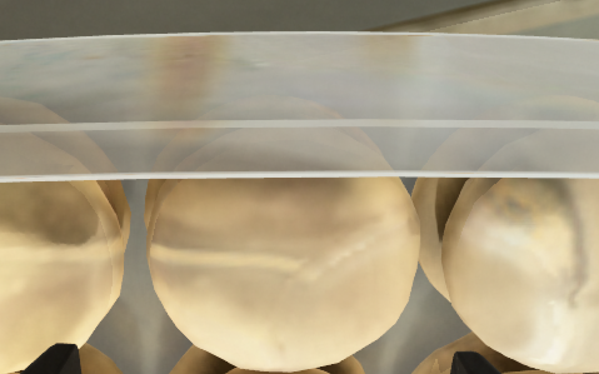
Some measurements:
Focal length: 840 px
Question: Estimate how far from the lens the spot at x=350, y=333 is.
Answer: Approx. 5.3 inches

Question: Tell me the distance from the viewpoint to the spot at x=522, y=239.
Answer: Approx. 5.0 inches

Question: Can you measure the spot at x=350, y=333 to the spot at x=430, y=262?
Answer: Approx. 0.9 inches

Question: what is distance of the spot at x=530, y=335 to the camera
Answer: Approx. 5.3 inches

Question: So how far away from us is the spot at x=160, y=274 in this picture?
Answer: Approx. 5.2 inches

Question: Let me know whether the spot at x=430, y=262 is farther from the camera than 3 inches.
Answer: Yep

